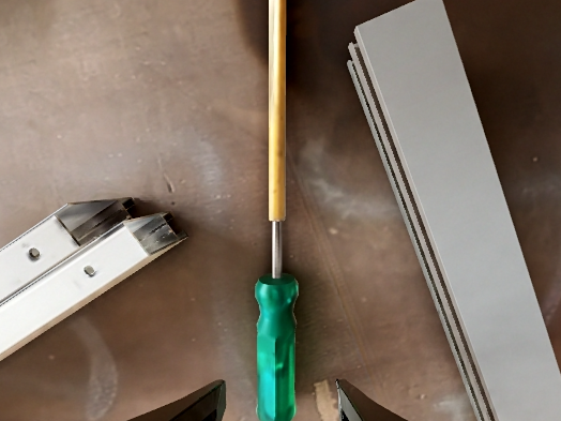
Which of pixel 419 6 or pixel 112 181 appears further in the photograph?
pixel 112 181

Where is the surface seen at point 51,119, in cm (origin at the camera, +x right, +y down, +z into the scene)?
(-13.5, -5.5, 16.1)

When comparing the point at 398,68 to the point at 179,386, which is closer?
the point at 398,68

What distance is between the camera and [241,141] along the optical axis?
15.4cm

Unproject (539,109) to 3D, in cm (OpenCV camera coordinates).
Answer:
(16.5, -6.4, 13.7)

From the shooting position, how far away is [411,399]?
16.6cm

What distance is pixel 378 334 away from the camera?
0.533 feet

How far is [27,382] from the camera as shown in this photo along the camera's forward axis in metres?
0.185

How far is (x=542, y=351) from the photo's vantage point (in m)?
0.118

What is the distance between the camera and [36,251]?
6.00 inches

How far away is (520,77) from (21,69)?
11.86 inches

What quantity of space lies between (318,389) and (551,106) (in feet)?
0.801

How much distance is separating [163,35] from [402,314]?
0.760 ft

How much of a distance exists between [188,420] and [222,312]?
7.9cm

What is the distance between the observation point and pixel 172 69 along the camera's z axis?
15.2cm

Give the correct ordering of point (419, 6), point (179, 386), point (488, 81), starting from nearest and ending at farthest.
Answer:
point (419, 6) < point (488, 81) < point (179, 386)

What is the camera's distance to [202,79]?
15.1 centimetres
